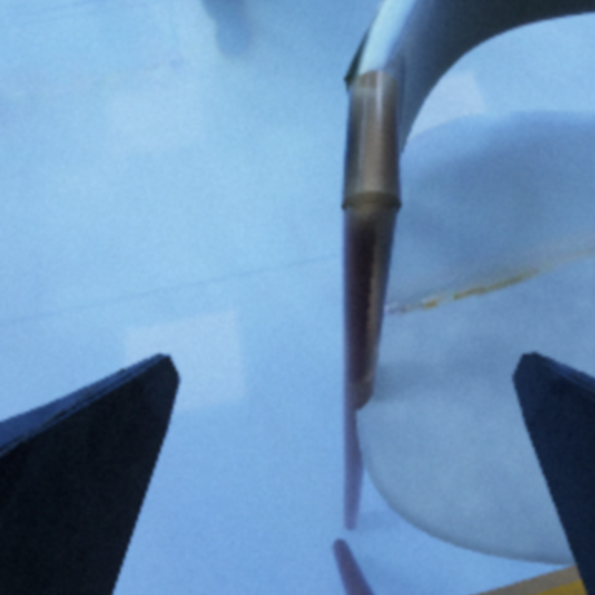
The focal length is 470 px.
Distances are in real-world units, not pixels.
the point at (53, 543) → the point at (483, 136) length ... 489mm
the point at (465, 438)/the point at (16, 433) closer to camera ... The point at (16, 433)
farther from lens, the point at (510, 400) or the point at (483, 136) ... The point at (483, 136)
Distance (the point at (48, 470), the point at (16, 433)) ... 8mm
